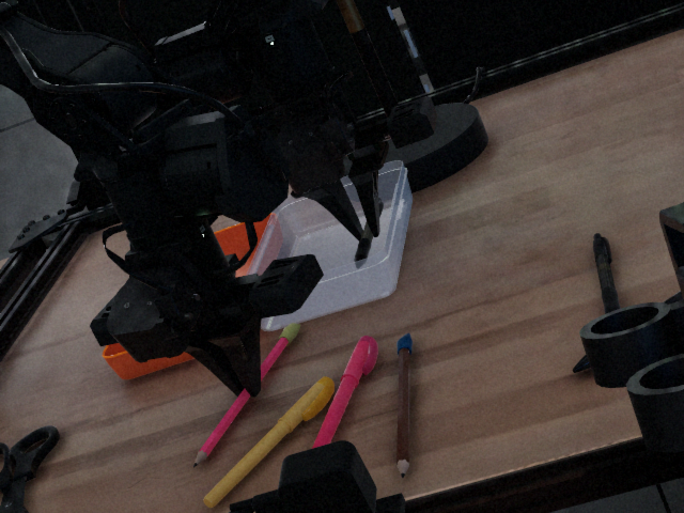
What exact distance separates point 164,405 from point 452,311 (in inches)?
9.52

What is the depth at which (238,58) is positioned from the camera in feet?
3.599

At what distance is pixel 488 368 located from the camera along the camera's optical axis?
3.003 feet

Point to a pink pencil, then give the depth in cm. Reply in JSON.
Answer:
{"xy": [215, 435], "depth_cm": 97.0}

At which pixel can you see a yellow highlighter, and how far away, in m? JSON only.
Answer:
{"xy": [319, 401], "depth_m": 0.952}

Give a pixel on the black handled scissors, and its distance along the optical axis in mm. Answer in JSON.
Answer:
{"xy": [30, 464], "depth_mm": 1047}

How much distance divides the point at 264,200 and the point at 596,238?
0.264 metres

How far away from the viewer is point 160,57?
110.4 cm

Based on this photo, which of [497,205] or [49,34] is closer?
[49,34]

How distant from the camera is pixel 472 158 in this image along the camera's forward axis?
1.283 meters

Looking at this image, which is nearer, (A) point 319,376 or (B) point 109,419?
(A) point 319,376

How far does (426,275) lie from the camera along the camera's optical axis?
3.582 feet

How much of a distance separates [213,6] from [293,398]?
12.19 inches

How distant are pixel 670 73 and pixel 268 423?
0.562m

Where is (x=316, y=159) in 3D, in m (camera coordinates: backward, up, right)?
(-1.047, 0.075, -0.019)

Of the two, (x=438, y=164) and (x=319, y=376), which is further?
(x=438, y=164)

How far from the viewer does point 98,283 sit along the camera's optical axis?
1400 mm

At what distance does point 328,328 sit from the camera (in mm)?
1075

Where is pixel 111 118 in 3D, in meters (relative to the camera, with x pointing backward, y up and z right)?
(-0.900, 0.092, -0.153)

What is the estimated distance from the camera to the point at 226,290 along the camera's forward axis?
96.8cm

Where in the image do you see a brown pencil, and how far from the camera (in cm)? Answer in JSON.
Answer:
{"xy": [402, 423], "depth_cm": 87.7}

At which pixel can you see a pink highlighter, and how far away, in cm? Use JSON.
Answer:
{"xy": [368, 350], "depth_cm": 99.2}

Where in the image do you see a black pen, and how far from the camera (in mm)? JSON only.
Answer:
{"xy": [612, 298], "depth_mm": 911}
